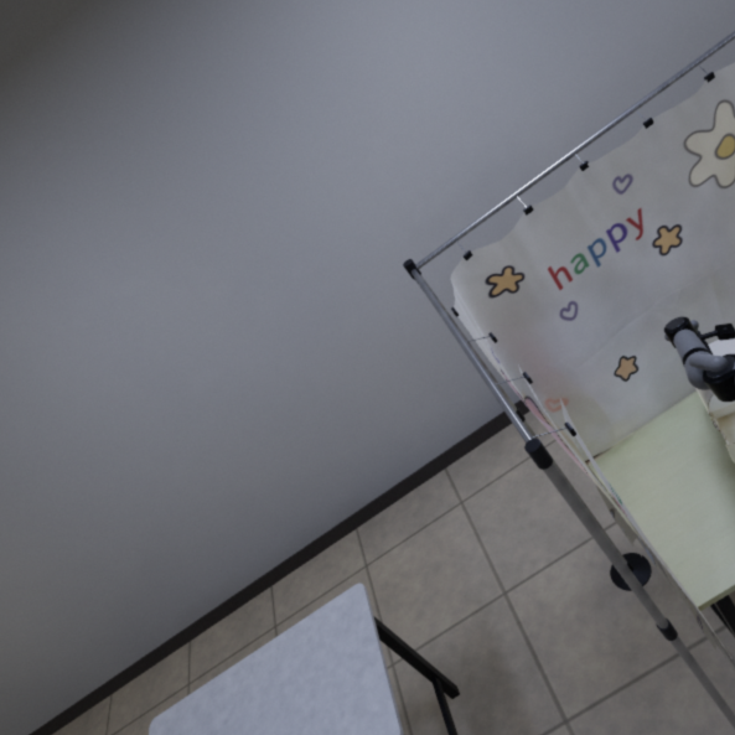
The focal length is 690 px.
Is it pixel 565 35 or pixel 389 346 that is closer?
pixel 565 35

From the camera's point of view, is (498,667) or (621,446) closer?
(621,446)

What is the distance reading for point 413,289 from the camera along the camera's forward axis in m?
3.157

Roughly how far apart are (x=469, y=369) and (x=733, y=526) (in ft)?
5.732

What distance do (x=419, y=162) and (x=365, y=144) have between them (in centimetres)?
24.8

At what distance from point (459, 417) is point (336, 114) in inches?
64.51

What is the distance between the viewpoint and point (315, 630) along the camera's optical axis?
2420 millimetres

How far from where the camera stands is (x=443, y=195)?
2963 millimetres

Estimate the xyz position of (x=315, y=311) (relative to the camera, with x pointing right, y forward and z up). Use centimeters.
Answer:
(-23.6, 311.5, 25.3)

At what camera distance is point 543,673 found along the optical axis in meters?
2.621

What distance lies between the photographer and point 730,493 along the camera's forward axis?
1868mm

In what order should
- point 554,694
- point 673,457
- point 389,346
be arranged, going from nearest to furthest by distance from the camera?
point 673,457
point 554,694
point 389,346

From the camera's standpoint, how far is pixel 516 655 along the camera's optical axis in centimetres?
273.8

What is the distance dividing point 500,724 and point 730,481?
1343 mm

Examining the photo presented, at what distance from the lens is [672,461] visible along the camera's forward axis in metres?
2.043

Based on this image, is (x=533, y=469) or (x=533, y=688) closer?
(x=533, y=688)

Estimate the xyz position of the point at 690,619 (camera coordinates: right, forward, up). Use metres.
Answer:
(1.158, 2.442, -0.901)

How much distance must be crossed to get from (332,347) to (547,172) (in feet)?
5.305

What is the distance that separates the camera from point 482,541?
3228 mm

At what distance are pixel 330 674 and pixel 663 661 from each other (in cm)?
117.4

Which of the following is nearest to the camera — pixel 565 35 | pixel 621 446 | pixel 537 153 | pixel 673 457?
pixel 673 457

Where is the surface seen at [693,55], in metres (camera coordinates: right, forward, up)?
(1.372, 2.877, 1.315)

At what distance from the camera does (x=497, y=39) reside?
269.2 cm
